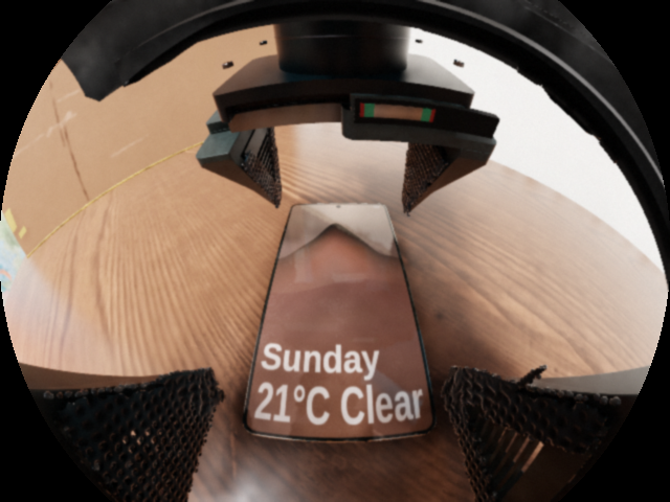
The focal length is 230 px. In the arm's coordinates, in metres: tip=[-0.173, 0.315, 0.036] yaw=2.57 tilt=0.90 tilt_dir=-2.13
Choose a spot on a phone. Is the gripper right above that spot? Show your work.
Phone: at (330, 273)
Spot straight below the gripper: (331, 395)
Error right in the picture ≈ -0.002 m
Error up in the picture ≈ 0.065 m
Picture right, in the arm's axes = (cos(yaw), sin(yaw)) = (cos(2.57), sin(2.57)) = (-0.841, 0.541)
Picture up, in the arm's axes = (-sin(yaw), cos(yaw)) = (-0.541, -0.841)
Move = error right × picture right + error up × picture up = -0.002 × (-0.841, 0.541) + 0.065 × (-0.541, -0.841) = (-0.033, -0.056) m
Target = tip + move = (-0.173, 0.315) + (-0.033, -0.056) = (-0.206, 0.259) m
Distance to move = √((-0.033)² + (-0.056)²) = 0.065 m
Lined up (within 0.02 m)? 0.065 ≥ 0.02, so no
